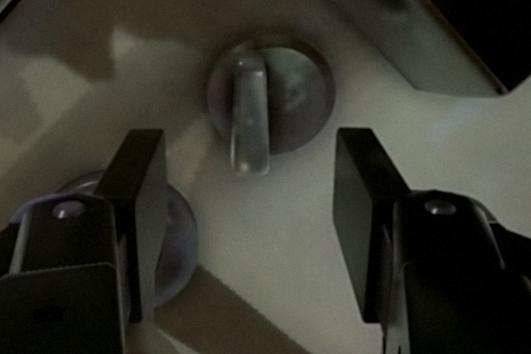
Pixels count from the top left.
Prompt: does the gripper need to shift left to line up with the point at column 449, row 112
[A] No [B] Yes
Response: A

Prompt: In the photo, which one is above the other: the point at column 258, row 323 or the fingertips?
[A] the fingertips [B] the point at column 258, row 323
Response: A

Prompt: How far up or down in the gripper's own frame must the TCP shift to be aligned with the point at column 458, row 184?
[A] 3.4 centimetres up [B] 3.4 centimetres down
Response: B

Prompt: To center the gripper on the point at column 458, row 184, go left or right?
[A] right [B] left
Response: A

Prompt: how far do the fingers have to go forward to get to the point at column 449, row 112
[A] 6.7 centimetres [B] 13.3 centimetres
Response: A

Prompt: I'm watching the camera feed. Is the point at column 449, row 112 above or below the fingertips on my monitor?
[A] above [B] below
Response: A

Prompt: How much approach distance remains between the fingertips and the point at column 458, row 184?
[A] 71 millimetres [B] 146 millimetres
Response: A

